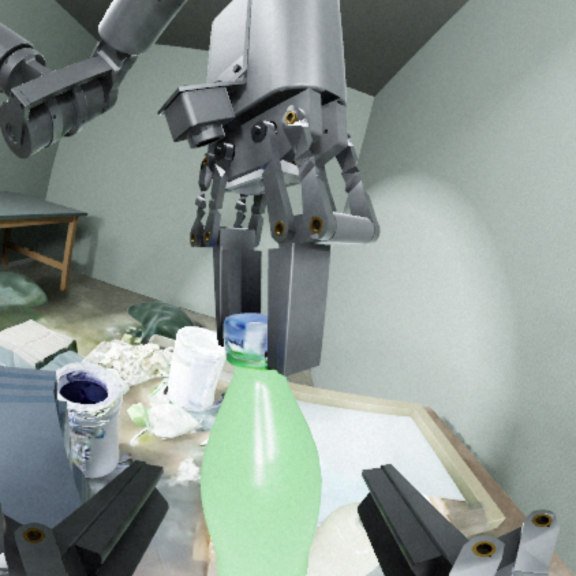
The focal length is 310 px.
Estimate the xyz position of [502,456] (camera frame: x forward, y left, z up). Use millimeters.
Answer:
(629, -596, -478)

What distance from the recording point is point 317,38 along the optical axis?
4.08 inches

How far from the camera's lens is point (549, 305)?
634 mm

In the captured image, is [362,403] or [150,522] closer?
[150,522]

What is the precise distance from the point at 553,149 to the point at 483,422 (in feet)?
2.848

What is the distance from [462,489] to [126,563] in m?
0.724

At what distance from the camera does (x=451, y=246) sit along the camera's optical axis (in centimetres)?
119.5

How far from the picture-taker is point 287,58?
10.5 centimetres

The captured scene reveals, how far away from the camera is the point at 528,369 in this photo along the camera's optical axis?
0.654 metres

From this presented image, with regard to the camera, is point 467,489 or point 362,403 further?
point 362,403

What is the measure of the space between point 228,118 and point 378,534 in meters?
0.173

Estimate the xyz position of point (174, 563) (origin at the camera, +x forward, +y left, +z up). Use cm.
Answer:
(26.8, 13.8, -35.8)

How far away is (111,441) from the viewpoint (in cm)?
35.4

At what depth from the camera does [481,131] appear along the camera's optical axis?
1.051 meters

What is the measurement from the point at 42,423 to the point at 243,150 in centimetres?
22.8

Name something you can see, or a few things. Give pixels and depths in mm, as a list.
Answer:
- green bottle (279, 516): 129 mm
- crumpled rags (160, 365): 692 mm

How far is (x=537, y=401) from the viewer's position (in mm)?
589

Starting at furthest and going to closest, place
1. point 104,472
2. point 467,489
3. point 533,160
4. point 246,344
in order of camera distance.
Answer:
1. point 533,160
2. point 467,489
3. point 104,472
4. point 246,344
